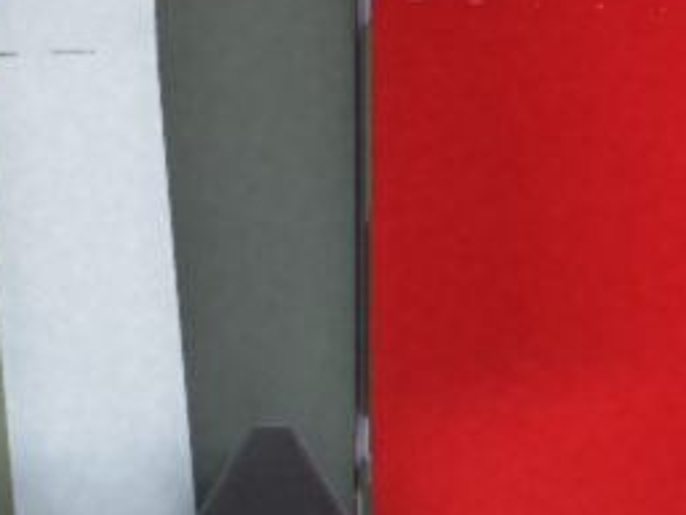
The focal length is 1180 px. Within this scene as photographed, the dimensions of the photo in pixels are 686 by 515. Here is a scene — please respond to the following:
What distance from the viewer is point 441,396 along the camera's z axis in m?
0.127

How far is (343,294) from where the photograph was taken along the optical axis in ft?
0.406

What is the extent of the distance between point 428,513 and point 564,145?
0.043 m

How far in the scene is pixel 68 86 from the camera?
105mm

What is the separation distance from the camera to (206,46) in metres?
0.114

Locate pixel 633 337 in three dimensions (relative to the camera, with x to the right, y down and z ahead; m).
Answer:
(0.033, 0.009, 0.138)

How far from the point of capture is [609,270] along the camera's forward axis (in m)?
0.135

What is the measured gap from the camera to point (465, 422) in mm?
128

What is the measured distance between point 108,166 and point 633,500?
0.242 ft

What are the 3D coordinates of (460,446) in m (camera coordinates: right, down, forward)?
(0.013, 0.020, 0.128)

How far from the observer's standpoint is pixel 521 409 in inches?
5.18

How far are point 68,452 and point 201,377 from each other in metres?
0.017

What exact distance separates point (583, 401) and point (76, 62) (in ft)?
0.225

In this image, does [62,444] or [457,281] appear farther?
[457,281]

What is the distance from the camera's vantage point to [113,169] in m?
0.107

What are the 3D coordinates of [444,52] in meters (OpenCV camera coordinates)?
(0.010, -0.021, 0.122)

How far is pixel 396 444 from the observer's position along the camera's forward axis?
0.408 ft

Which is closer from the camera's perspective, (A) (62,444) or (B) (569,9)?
(A) (62,444)

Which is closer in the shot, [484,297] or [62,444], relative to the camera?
[62,444]

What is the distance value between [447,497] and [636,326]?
0.100ft
